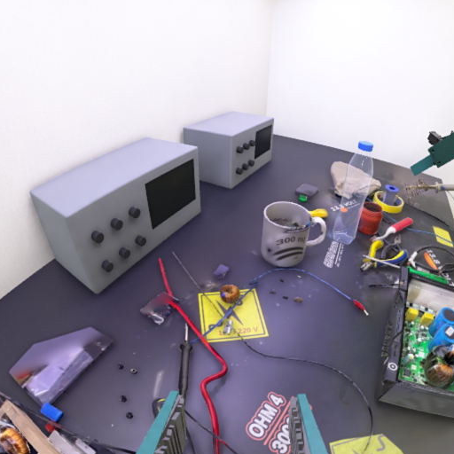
Q: How far should the end effector advance along its axis to be level with the red audio cable seen at 204,391 (metres)?
A: For the fingertips to be even with the red audio cable seen at 204,391, the arm must advance 0.150 m.
Q: Which way to the wooden parts box seen at 32,431 from the tool tip, left or right?
A: The side of the gripper that the wooden parts box seen at 32,431 is on is the left.
Q: In the wrist camera image, what side-to-side and up-down translation aligns the tool tip with the oscilloscope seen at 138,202 (metres)?
A: The horizontal and vertical correction to target the oscilloscope is 0.188 m to the left and 0.111 m up.
Q: fingers to the light grey block seen at 75,447 how far
(in metres)
A: The light grey block seen at 75,447 is located 0.276 m from the end effector's fingertips.
Q: On which side, left or right, of the fingers is the black amplifier case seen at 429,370?
A: To bring the tool in line with the black amplifier case, nudge it right.
Q: Please give the horizontal and the vertical move that line up the jaws with pixel 321,422. (in metres)
A: In the plane perpendicular to the gripper's axis, the tool must move to align with pixel 321,422 by 0.090 m to the right and 0.154 m down.
Q: Forward gap along the gripper's pointing direction between gripper tips and the wooden parts box seen at 32,431 (metres)?
A: The forward offset of the wooden parts box seen at 32,431 from the gripper's fingertips along the approach axis is 0.051 m.
